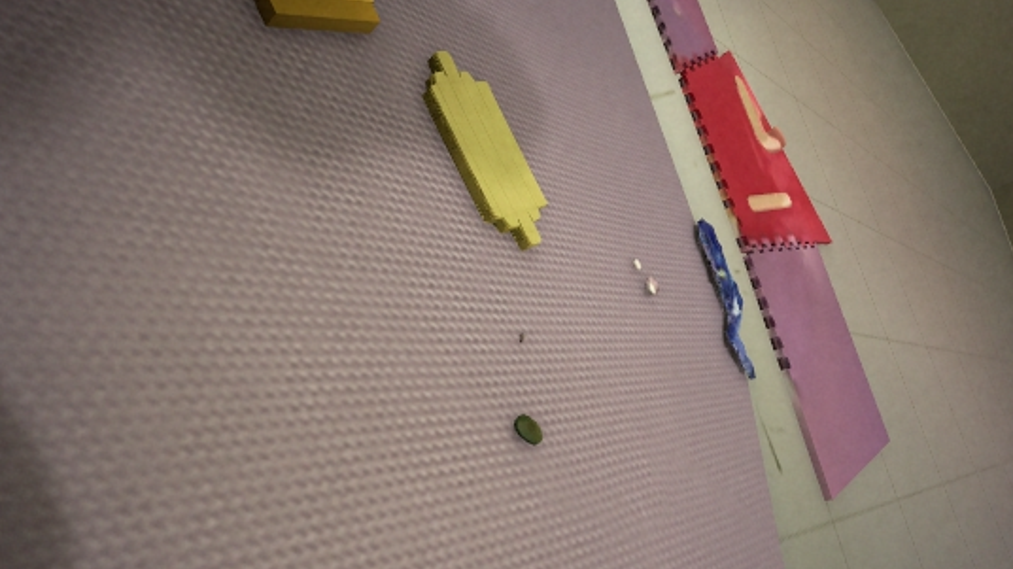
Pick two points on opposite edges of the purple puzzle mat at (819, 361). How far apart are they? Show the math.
True size ~ 32.8 cm
Opposite edges: (781, 246), (857, 473)
Apparent size = sqrt((857 - 781)**2 + (473 - 246)**2) = 239 px
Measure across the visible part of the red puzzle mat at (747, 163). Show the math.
True size ~ 30.8 cm
Opposite edges: (701, 62), (786, 247)
Apparent size = sqrt((786 - 701)**2 + (247 - 62)**2) = 204 px
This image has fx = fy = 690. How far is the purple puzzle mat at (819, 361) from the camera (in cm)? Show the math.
Distance from the camera = focal length * true size / apparent size = 690 * 32.8 / 239 = 94.7 cm
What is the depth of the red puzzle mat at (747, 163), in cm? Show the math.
Distance from the camera = focal length * true size / apparent size = 690 * 30.8 / 204 = 104.2 cm
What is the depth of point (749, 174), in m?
1.013
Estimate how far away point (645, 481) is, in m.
0.581
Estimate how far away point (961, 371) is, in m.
1.562
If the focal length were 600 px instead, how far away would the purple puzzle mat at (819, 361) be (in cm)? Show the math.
Distance from the camera = focal length * true size / apparent size = 600 * 32.8 / 239 = 82.3 cm
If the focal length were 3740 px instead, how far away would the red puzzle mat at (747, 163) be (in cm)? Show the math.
Distance from the camera = focal length * true size / apparent size = 3740 * 30.8 / 204 = 564.7 cm
